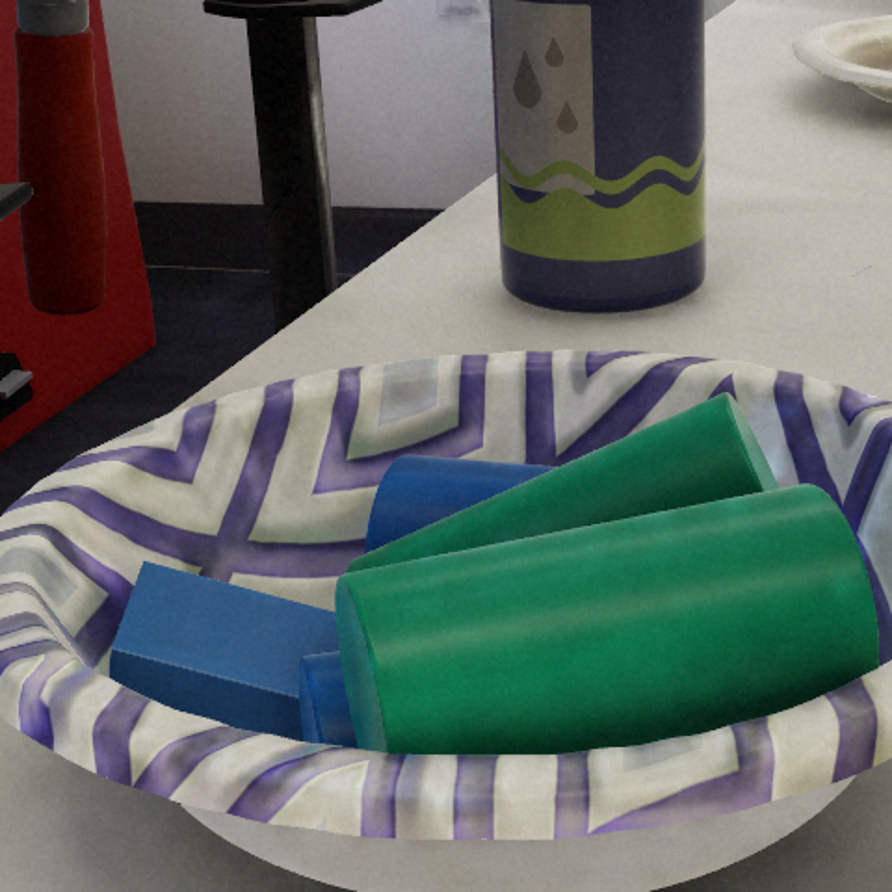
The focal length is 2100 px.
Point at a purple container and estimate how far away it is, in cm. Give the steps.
Position in the image: (565, 118)
Edges: (496, 157), (705, 157)
Size in pixels = 705 - 496 = 209 px
Actual size: about 5.0 cm
Distance = focal length * actual size / size in pixels = 2100 * 5.0 / 209 = 50.2 cm
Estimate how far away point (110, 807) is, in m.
0.30
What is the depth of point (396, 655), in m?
0.23
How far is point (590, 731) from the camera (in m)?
0.24
